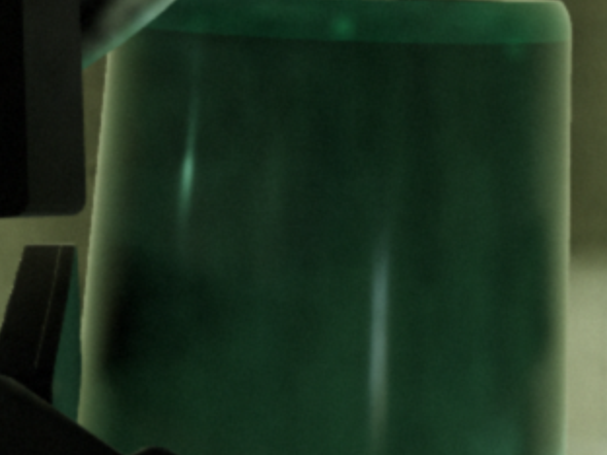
Between pixel (41, 364) and pixel (181, 205), the one more in the foreground is pixel (41, 364).
Measured from the camera, pixel (491, 4) sits behind pixel (100, 51) by 56 millimeters.
From the lens, pixel (500, 170) is about 143 millimeters away.
Along the camera's viewing axis, pixel (318, 140) is 135 millimeters out.
From the lens, pixel (419, 92) is about 136 millimeters away.
